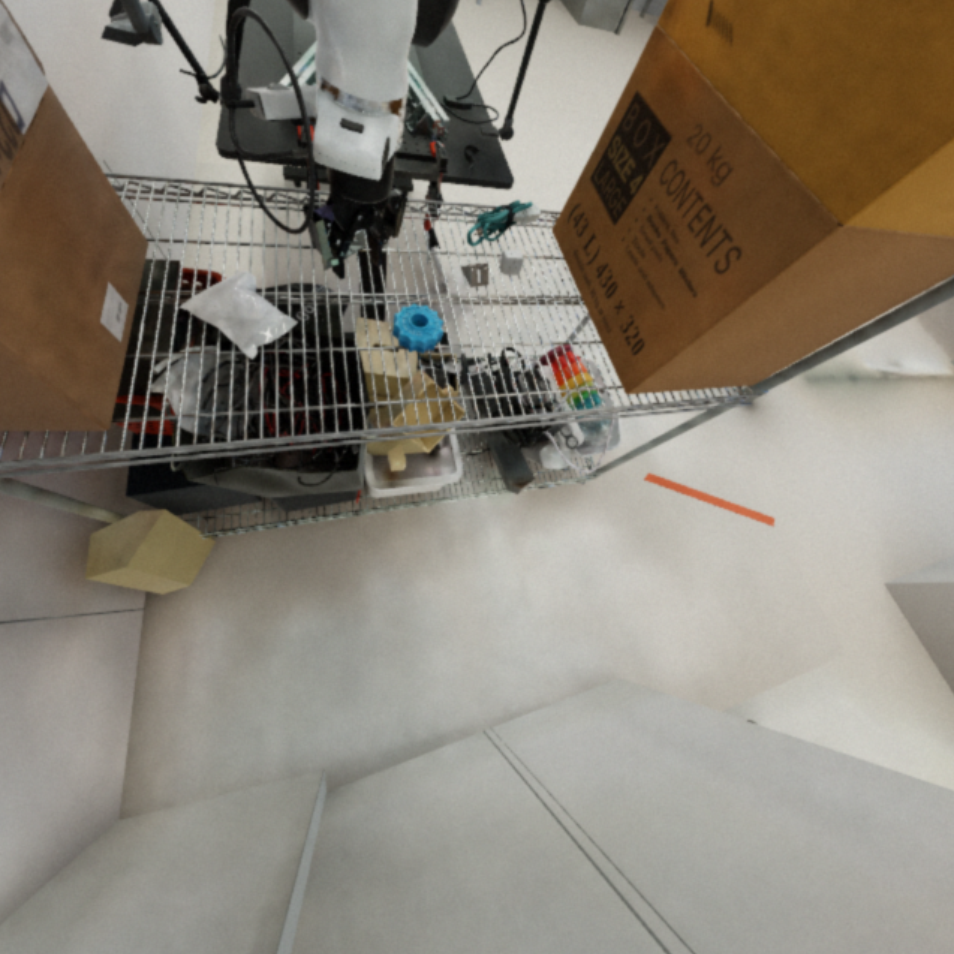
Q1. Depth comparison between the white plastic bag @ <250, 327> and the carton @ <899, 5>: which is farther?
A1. white plastic bag

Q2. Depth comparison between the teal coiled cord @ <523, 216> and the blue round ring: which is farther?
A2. teal coiled cord

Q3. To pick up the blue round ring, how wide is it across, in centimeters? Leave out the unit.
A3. 8.0

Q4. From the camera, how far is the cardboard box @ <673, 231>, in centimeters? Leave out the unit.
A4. 52.2

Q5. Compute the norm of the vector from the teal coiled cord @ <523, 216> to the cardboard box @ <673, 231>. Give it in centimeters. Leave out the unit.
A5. 32.7

